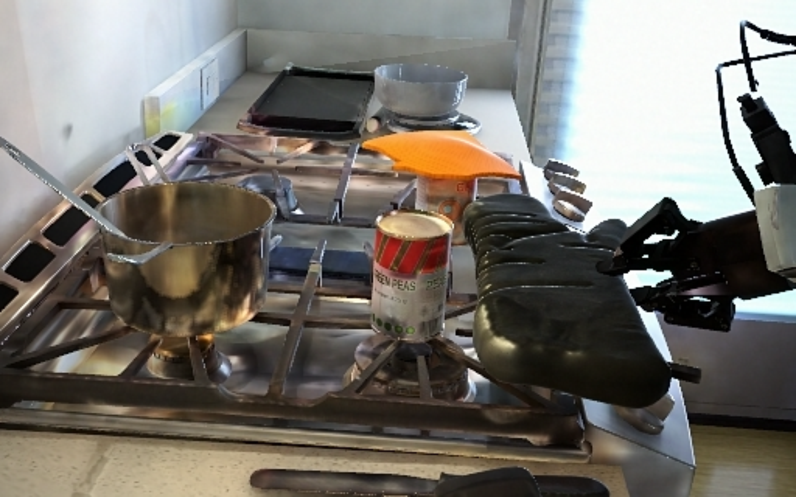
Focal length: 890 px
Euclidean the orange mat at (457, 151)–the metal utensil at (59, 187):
0.45 m.
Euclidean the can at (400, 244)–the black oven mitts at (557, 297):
0.15 m.
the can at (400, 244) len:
0.13 m.
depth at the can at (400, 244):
0.81 m.
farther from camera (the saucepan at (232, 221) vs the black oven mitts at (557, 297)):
The saucepan.
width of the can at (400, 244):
0.07 m.
